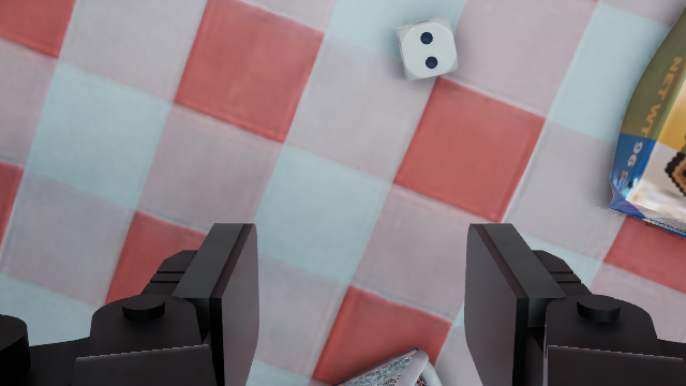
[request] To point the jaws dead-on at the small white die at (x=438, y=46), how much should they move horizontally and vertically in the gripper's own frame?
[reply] To line the gripper up with the small white die at (x=438, y=46) in its own frame, it should move 27 millimeters to the right and 30 millimeters up.
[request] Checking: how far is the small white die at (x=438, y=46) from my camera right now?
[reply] 258 millimeters or so.
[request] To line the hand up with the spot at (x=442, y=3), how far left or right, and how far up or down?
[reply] Adjust 30 millimeters to the right and 43 millimeters up.
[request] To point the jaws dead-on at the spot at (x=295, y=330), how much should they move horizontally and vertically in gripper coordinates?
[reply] Aligning the claw with the spot at (x=295, y=330) in the tool frame takes 21 millimeters to the left and 74 millimeters down.
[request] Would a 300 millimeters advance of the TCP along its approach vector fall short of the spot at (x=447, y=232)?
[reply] no
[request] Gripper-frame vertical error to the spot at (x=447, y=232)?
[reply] The up/down move of the end effector in its own frame that lines it up with the spot at (x=447, y=232) is 37 millimeters down.
